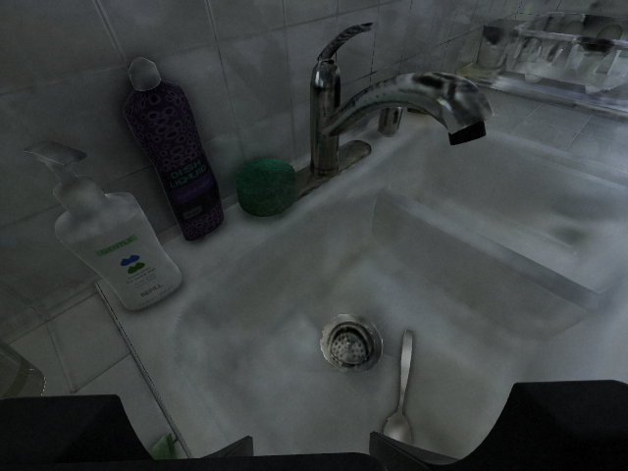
(1) Which is nearer to the camera, would you say: the metal spoon @ (398,429) or the soap dispenser bottle @ (135,253)?
Solution: soap dispenser bottle
(2) The dish rack @ (513,38) vs the purple soap bottle @ (193,197): how much deeper into the scene is the first, in cm? Just the number.
Solution: 37.9
(3) How far off is the green sponge @ (278,184) from the soap dispenser bottle @ (135,253), in cm? Just the number.
Solution: 21.2
(4) At what distance from the camera does the green sponge @ (278,184) appear, in cm? Just the number.
Solution: 43.4
(5) Which is the far one, point (112,414) or point (139,112)?
Solution: point (139,112)
(6) Please tell me the depth of point (29,38) as seen from the camera. (Unit: cm) Just the number.
Solution: 24.2
